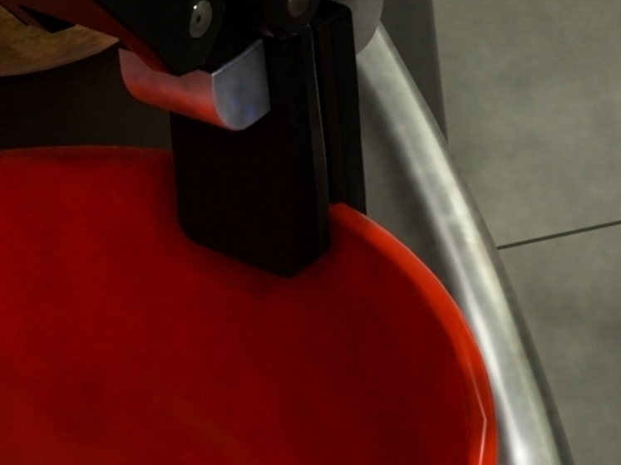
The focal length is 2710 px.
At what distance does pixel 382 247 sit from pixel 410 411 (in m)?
0.02

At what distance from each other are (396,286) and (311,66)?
32 mm

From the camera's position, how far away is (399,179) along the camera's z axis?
0.60 m

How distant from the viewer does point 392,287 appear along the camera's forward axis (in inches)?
14.30

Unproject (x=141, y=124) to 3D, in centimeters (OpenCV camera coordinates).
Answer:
(-3.1, -2.0, 50.2)

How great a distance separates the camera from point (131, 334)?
15.79 inches

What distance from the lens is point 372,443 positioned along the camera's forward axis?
0.38 m

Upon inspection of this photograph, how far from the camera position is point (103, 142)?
0.50 m

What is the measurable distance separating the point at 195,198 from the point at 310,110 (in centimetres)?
2.5

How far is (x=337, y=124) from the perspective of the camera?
0.37m

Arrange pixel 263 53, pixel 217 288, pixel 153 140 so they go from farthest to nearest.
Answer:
pixel 153 140, pixel 217 288, pixel 263 53

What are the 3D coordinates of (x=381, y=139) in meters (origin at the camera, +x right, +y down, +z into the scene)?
(0.016, -0.021, 0.614)

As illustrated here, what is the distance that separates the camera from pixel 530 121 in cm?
186.6

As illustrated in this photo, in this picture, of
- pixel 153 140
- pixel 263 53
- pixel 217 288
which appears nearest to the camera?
pixel 263 53

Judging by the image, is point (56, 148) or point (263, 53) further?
point (56, 148)

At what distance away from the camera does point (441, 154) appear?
0.61 meters

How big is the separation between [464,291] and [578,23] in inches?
54.88

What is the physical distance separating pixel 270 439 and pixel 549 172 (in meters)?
1.44

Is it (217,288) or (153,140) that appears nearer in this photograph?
(217,288)

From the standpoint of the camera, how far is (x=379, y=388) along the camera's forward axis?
0.37 meters

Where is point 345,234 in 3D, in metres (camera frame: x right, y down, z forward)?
(0.005, 0.000, 0.369)

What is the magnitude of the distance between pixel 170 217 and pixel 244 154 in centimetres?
2.9
